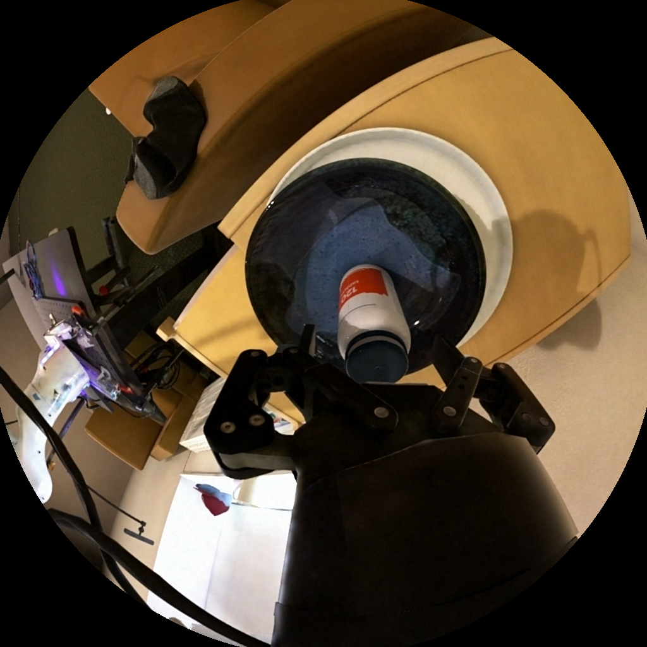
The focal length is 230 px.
**Question:** please estimate depth for the white pill bottle located at column 371, row 324
**Answer:** 137 millimetres

**Question:** The dark grey socks located at column 158, row 177 closer than 70 millimetres to the lens?
**Answer:** no

**Question:** What's the camera depth reading for the surface at column 202, row 247?
**Answer:** 857 millimetres

**Question:** Estimate the true distance between the white pill bottle located at column 371, row 324 and the dark grey socks located at column 158, row 177.
**Answer:** 279 millimetres

**Question:** Need depth of the surface at column 529, row 249 from the camera.
**Answer:** 179 millimetres

**Question:** Which is the closer of the two, the surface at column 383, row 197 or the surface at column 505, row 373?
**Answer:** the surface at column 505, row 373

**Question:** how far behind the surface at column 455, row 134, depth-wise, is the surface at column 133, row 343?
**Answer:** 1007 millimetres

